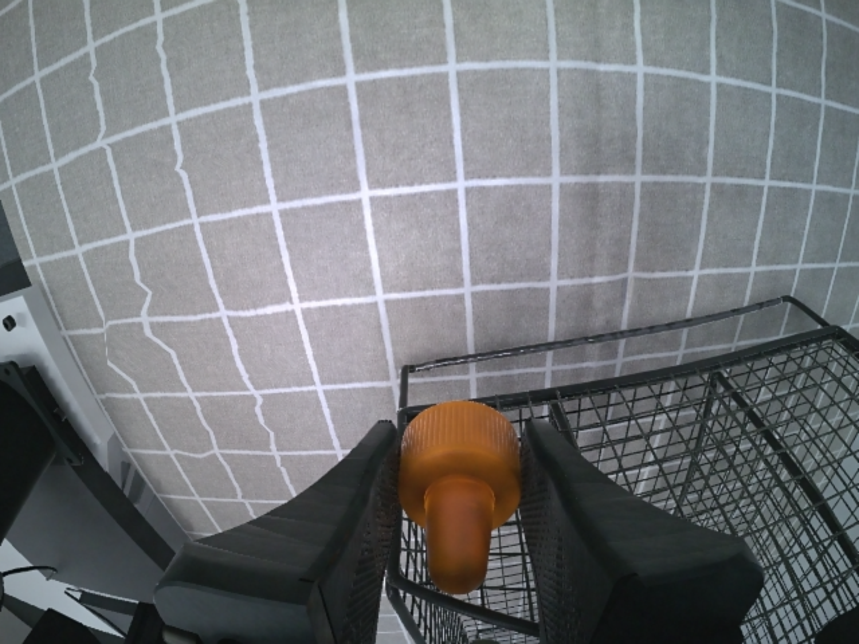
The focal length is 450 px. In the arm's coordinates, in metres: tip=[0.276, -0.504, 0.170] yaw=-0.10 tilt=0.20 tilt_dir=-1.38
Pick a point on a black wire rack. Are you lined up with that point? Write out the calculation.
Black wire rack: at (780, 348)
Where the gripper would land: (443, 293)
Error right in the image ≈ 0.157 m
Error up in the image ≈ -0.009 m
Image right, in the arm's axes = (cos(yaw), sin(yaw)) = (cos(-0.10), sin(-0.10)) = (0.995, -0.100)
Image up, in the arm's axes = (-sin(yaw), cos(yaw)) = (0.100, 0.995)
Move = error right * image right + error up * image up = 0.157 * (0.995, -0.100) + (-0.009) * (0.100, 0.995) = (0.155, -0.025) m
New position = tip + move = (0.276, -0.504) + (0.155, -0.025) = (0.431, -0.529) m
Distance to move = sqrt(0.155^2 + (-0.025)^2) = 0.157 m
Lined up (within 0.02 m)? 0.157 >= 0.02, so no
